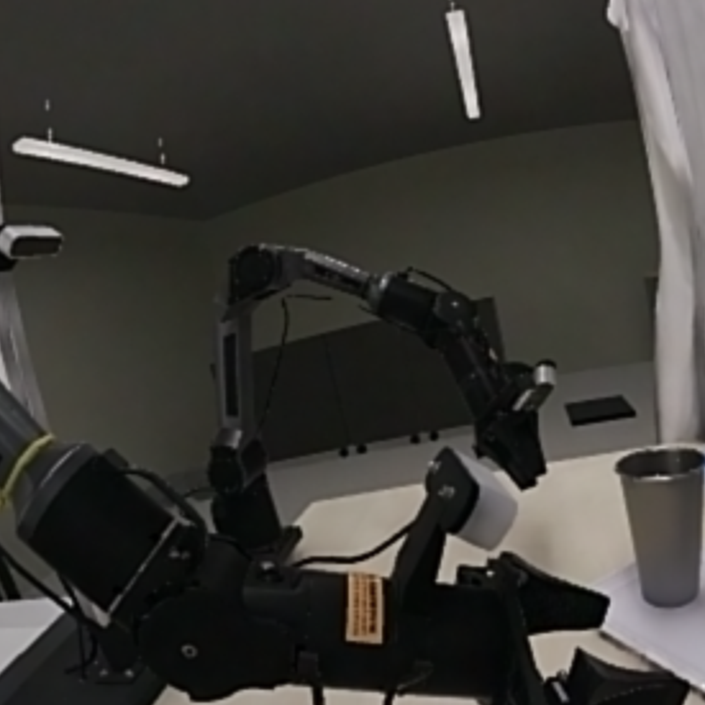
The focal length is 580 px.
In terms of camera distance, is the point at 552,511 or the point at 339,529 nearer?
the point at 552,511

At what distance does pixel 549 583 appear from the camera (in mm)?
299

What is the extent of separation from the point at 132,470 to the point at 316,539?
2.420 feet

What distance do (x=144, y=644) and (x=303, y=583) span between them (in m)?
0.077

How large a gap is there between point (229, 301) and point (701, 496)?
0.594m

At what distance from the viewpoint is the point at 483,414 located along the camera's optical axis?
2.049ft

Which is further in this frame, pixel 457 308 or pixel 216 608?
pixel 457 308

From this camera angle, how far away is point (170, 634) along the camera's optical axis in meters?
0.218

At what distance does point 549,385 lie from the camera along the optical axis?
2.168ft

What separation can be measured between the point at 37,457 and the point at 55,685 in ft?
1.874

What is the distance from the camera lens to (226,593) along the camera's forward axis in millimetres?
230

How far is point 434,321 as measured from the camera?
702 millimetres

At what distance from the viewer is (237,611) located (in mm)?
222

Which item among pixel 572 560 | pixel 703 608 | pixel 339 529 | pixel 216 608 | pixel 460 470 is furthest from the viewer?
pixel 339 529

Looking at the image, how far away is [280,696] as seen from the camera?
0.507m

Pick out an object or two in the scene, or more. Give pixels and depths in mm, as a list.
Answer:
- gray metal cup [657,521]: 446 mm

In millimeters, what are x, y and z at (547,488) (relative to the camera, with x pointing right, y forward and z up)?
(316, 885, -217)

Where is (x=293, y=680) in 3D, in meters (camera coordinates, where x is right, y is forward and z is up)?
(-0.032, 0.228, -0.142)
